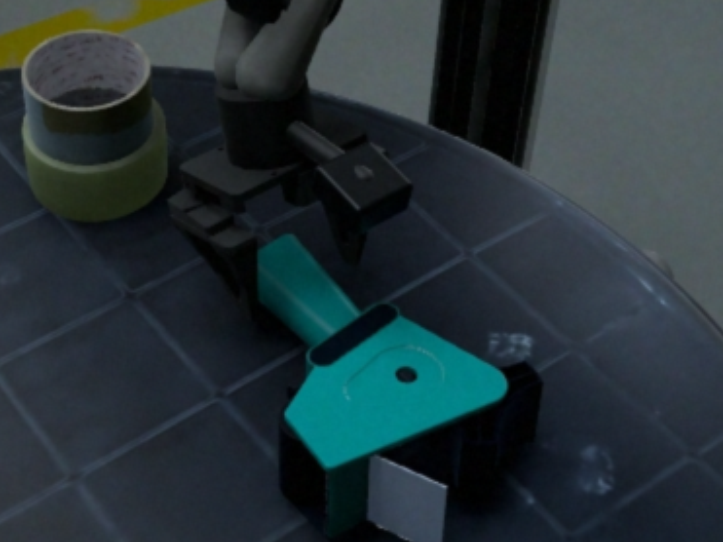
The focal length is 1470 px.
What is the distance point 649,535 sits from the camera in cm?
85.7

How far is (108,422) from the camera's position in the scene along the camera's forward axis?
0.892m

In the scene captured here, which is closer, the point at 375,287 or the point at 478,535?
the point at 478,535

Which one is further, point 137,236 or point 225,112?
point 137,236

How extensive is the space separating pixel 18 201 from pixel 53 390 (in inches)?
6.78

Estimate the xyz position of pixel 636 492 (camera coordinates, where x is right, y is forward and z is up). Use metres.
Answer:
(0.161, 0.876, -0.129)

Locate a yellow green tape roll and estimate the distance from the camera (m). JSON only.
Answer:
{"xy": [47, 182], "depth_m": 0.987}

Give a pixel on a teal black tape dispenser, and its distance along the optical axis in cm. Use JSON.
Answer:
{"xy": [345, 449], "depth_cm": 80.0}

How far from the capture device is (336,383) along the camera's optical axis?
32.88 inches

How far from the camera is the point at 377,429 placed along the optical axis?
31.92 inches

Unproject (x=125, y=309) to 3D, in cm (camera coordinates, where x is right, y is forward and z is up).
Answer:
(-15.3, 95.4, -2.5)

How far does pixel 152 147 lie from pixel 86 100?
3.12 inches

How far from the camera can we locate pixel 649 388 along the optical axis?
3.056 ft

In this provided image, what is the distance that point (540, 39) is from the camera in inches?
54.08

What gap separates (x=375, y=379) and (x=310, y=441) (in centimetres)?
5.9

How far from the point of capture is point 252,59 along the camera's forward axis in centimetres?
84.1

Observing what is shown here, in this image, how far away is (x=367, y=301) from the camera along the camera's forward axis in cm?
96.9

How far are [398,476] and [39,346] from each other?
263mm

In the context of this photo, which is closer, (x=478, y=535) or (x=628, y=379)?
(x=478, y=535)
